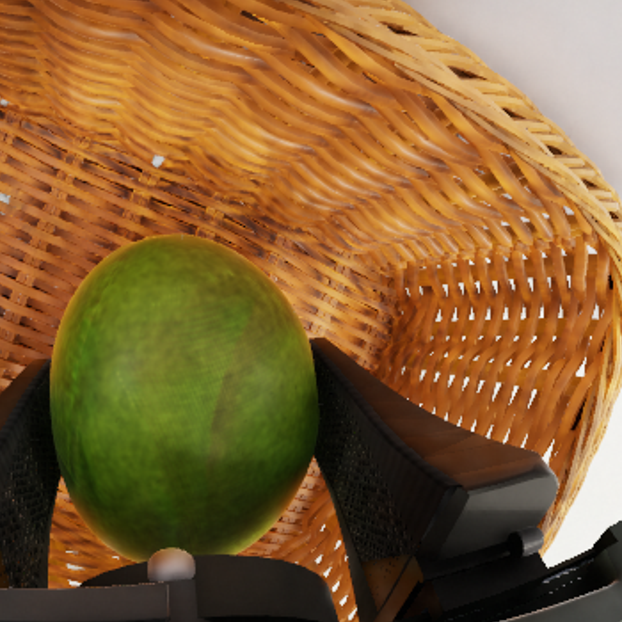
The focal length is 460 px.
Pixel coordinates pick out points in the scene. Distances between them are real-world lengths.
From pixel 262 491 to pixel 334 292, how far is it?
0.080 m

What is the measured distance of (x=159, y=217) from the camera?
5.11 inches

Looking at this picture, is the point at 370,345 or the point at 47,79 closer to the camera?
the point at 47,79

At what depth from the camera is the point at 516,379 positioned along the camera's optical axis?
0.424 feet

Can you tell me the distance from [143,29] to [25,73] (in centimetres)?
4.1

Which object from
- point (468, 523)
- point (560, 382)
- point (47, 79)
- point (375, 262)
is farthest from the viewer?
point (375, 262)

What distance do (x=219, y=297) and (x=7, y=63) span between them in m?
0.081

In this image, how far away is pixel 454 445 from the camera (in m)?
0.074

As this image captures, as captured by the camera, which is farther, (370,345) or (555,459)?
(370,345)

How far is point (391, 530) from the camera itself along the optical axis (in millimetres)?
74

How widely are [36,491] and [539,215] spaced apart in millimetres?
136

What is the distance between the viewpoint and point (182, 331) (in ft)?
0.265

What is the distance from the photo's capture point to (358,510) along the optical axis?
0.295 feet

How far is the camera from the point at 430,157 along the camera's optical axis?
0.333 ft

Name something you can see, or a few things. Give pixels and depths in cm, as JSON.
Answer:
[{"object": "green fruit", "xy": [187, 382], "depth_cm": 7.9}]

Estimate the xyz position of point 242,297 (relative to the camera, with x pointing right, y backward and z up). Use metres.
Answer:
(-0.013, -0.090, 0.003)

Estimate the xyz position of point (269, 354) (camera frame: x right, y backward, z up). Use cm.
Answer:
(-0.8, -9.0, -0.8)

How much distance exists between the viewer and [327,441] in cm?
10.8
